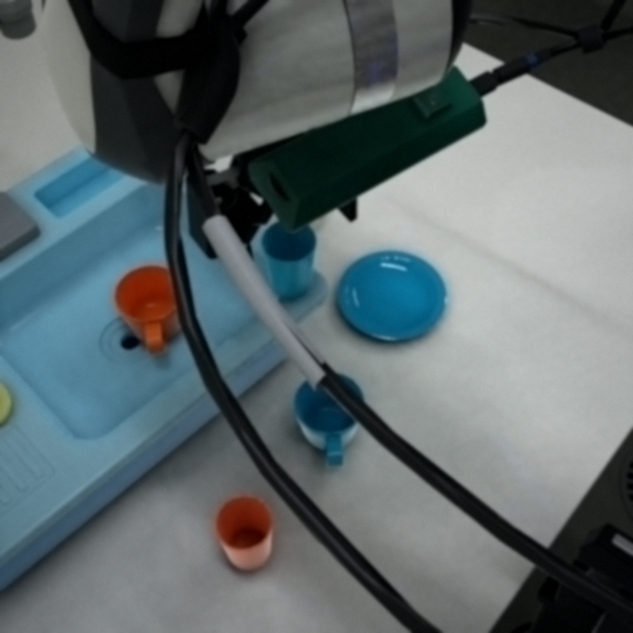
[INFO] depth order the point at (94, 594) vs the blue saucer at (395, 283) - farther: The blue saucer at (395, 283)
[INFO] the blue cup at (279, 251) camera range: 69.5 cm
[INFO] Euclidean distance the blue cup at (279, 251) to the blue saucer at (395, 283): 15.3 cm
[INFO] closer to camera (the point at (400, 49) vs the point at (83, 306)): The point at (400, 49)
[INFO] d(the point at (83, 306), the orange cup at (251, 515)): 23.9 cm
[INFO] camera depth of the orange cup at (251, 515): 66.1 cm
